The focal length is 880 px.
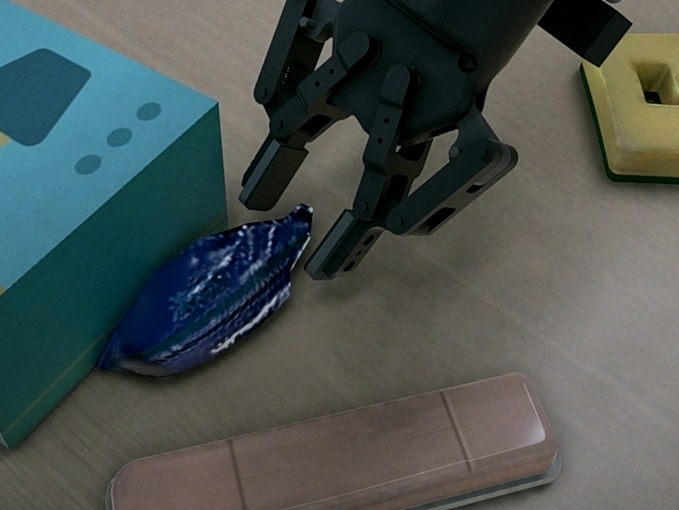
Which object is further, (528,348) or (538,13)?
(528,348)

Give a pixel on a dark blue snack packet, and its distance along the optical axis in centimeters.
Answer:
[171, 321], 38.3 centimeters

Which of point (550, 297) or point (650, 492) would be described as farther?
point (550, 297)

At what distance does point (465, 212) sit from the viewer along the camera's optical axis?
1.559 feet

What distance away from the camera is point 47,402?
15.20 inches

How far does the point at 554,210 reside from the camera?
0.479m

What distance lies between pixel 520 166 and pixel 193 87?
0.647 feet

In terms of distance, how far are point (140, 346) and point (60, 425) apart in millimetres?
51

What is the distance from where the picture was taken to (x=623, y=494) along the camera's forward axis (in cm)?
38.4

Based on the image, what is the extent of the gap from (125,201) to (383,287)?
143 mm

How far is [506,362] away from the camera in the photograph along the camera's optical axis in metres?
0.421

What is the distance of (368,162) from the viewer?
382 millimetres

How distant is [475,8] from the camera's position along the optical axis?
345mm

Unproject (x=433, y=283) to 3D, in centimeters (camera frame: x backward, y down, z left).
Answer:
(-44.6, 1.4, -4.8)

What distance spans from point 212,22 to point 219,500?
1.069 feet

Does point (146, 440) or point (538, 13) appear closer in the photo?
point (538, 13)

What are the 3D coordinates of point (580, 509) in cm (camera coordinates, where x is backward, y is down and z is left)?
(-37.9, 11.0, -10.4)

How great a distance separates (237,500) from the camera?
346 mm

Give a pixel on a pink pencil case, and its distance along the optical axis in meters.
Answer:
(406, 443), 0.363 meters
